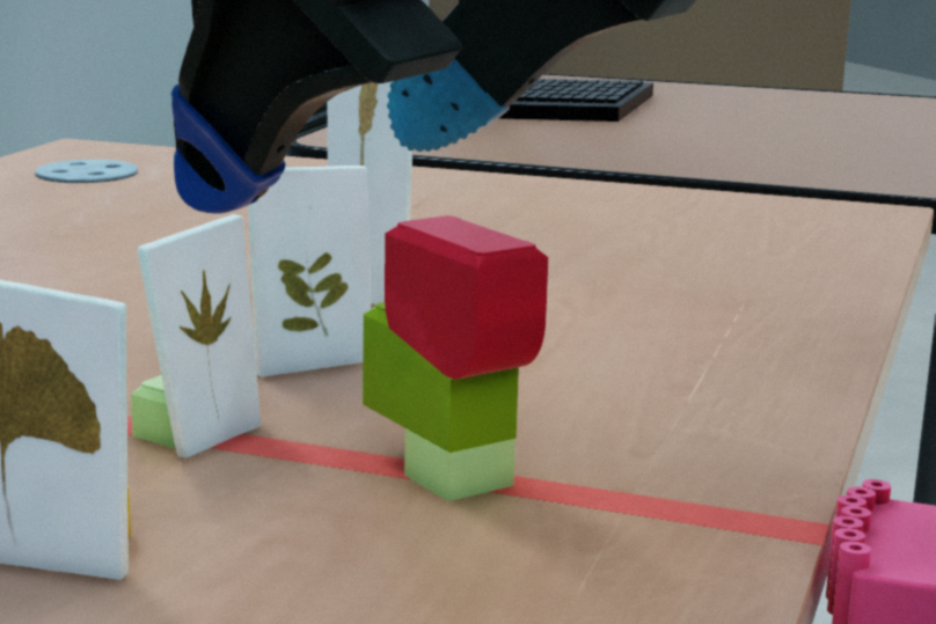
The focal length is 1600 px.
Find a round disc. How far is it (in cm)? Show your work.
Pixel: (123, 170)
Edge pixels: (36, 171), (137, 171)
Apparent size = 137 - 36 = 101 px
Physical size ~ 7.8 cm
Distance = focal length * physical size / apparent size = 1600 * 7.8 / 101 = 123.6 cm
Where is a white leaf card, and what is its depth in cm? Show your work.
Pixel: (172, 408)
Edge pixels: (180, 232), (198, 452)
Apparent size = sqrt((198 - 180)**2 + (452 - 232)**2) = 221 px
Physical size ~ 9.3 cm
Distance = focal length * physical size / apparent size = 1600 * 9.3 / 221 = 67.3 cm
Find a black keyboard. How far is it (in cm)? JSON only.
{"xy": [553, 108], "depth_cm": 149.8}
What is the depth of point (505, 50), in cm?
43.3
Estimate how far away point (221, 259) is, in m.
0.664
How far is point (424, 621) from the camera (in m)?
0.523
